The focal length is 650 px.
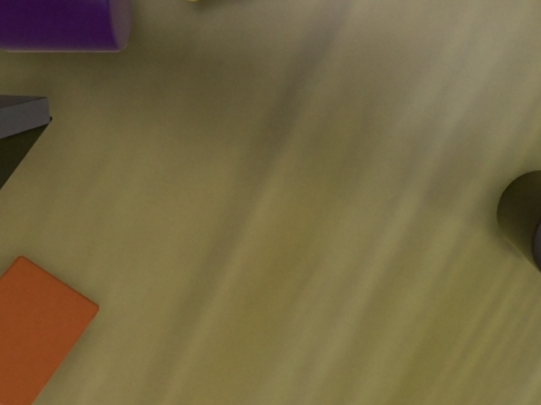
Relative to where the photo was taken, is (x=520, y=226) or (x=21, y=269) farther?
(x=21, y=269)

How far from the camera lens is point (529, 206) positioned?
0.188m

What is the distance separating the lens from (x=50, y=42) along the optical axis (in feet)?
0.587

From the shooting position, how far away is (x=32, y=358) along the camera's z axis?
210mm

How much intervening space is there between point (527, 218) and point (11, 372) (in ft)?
0.525

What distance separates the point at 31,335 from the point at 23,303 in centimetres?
1.0

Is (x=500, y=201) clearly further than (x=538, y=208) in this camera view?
Yes

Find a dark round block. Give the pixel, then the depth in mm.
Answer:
(535, 201), 186 mm

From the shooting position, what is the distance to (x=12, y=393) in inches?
8.06

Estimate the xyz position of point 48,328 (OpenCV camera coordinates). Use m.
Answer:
(-0.069, 0.039, 0.215)

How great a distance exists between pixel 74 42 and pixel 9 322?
0.090 meters

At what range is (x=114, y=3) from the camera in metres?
0.175

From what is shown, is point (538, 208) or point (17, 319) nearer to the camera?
point (538, 208)

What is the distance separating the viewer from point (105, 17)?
0.565ft

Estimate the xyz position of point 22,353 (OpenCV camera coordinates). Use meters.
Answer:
(-0.075, 0.045, 0.209)

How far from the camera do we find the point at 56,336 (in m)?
0.215

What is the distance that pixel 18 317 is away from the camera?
21.2 centimetres
